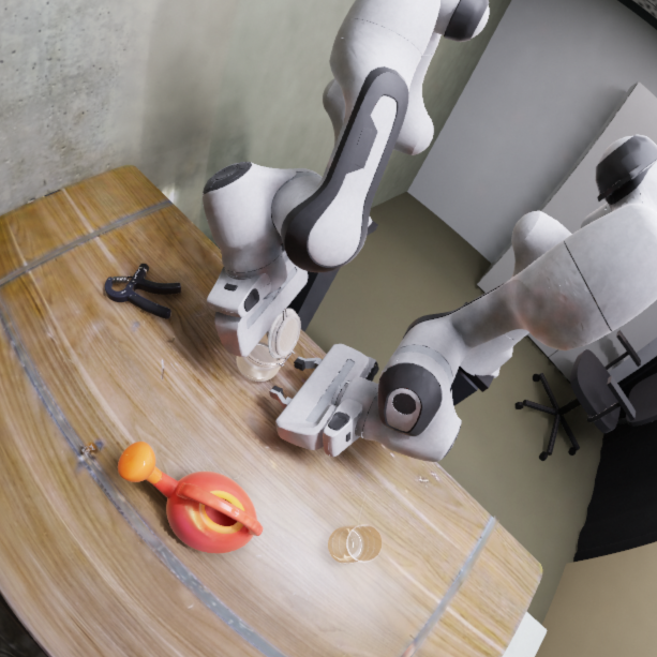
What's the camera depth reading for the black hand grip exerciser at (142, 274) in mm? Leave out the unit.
656

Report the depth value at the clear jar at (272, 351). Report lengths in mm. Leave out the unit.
538

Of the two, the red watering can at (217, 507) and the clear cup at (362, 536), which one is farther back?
clear cup

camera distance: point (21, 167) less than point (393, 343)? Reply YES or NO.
YES

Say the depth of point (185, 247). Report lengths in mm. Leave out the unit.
760

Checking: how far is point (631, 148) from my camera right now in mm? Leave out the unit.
274

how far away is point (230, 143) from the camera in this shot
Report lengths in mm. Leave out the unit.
1123

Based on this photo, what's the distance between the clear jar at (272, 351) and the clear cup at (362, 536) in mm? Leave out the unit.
344

